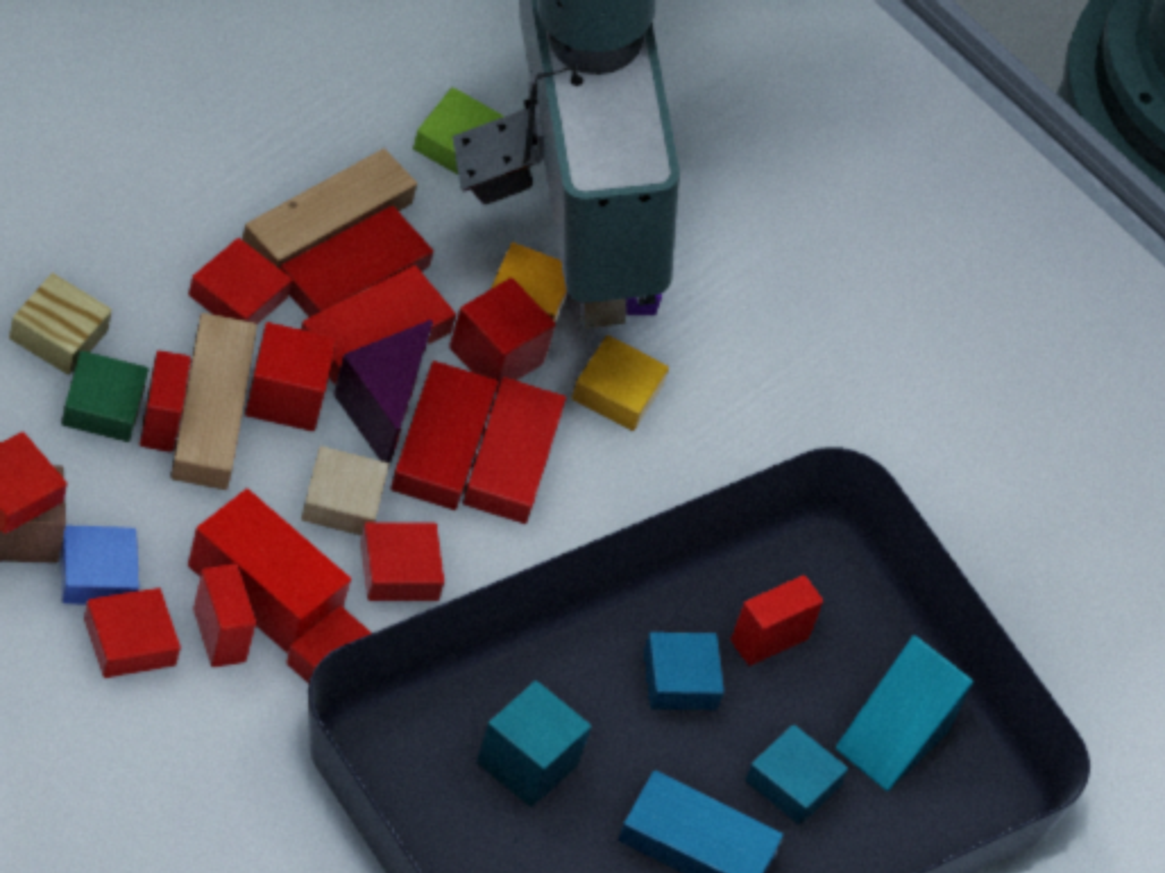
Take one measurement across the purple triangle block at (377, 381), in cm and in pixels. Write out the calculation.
Physical size ≈ 3.2 cm
Edge pixels: (340, 371), (412, 392)
Apparent size = √((412 - 340)² + (392 - 371)²) = 75 px
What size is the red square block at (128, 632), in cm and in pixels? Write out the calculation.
Physical size ≈ 3.2 cm
Edge pixels: (90, 640), (171, 625)
Apparent size = √((171 - 90)² + (640 - 625)²) = 82 px
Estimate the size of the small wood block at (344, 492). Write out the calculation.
Physical size ≈ 3.2 cm
Edge pixels: (335, 529), (354, 453)
Apparent size = √((354 - 335)² + (529 - 453)²) = 78 px
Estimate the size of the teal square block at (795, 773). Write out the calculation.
Physical size ≈ 3.2 cm
Edge pixels: (768, 746), (824, 802)
Apparent size = √((824 - 768)² + (802 - 746)²) = 79 px
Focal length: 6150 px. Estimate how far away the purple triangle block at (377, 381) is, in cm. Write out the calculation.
Distance from the camera = focal length × physical size / apparent size = 6150 × 3.2 / 75 = 262.4 cm
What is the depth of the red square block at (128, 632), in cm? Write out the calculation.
Distance from the camera = focal length × physical size / apparent size = 6150 × 3.2 / 82 = 240.0 cm
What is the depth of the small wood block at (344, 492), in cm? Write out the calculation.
Distance from the camera = focal length × physical size / apparent size = 6150 × 3.2 / 78 = 252.3 cm
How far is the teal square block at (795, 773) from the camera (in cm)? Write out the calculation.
Distance from the camera = focal length × physical size / apparent size = 6150 × 3.2 / 79 = 249.1 cm
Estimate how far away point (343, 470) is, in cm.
247.7
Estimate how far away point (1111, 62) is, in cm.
277.6
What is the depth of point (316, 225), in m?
2.541
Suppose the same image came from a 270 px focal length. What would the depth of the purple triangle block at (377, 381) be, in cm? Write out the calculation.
Distance from the camera = focal length × physical size / apparent size = 270 × 3.2 / 75 = 11.5 cm
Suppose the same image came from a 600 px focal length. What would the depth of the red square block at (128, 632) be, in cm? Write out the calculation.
Distance from the camera = focal length × physical size / apparent size = 600 × 3.2 / 82 = 23.4 cm
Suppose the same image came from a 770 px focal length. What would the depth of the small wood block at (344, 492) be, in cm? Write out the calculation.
Distance from the camera = focal length × physical size / apparent size = 770 × 3.2 / 78 = 31.6 cm
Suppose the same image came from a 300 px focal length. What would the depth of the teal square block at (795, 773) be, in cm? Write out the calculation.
Distance from the camera = focal length × physical size / apparent size = 300 × 3.2 / 79 = 12.2 cm
